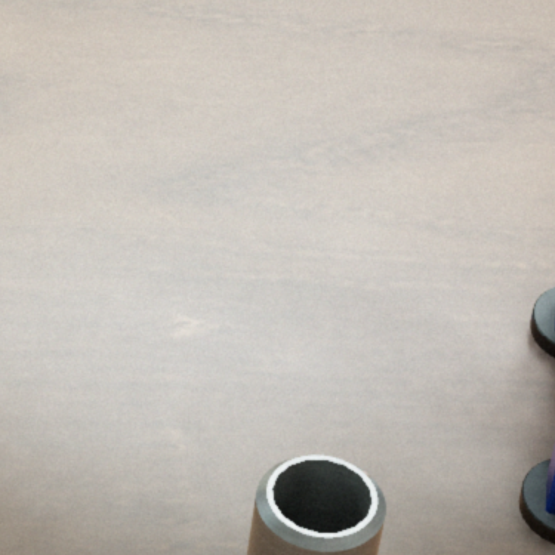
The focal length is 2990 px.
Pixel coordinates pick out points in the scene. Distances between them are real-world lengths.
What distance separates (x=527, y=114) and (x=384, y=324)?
0.268 feet

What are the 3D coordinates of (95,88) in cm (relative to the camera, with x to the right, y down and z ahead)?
(-4.1, -4.3, 67.7)

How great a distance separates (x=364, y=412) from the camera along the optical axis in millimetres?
610

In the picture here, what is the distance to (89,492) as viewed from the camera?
1.921 ft

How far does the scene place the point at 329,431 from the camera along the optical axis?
60.5cm

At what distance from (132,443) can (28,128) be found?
0.098 metres

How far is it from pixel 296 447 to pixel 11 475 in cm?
5.8

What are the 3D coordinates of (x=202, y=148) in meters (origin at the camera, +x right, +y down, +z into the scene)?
(-0.017, -0.029, 0.665)

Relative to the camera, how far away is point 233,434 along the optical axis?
0.601 metres

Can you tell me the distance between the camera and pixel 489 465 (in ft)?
1.978

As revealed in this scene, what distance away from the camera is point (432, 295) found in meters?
0.638

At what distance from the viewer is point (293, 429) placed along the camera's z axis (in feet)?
1.982

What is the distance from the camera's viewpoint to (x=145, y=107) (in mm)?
674

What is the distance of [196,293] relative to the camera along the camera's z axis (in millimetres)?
631

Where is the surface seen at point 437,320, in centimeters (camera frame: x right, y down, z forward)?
(3.4, 0.9, 63.3)
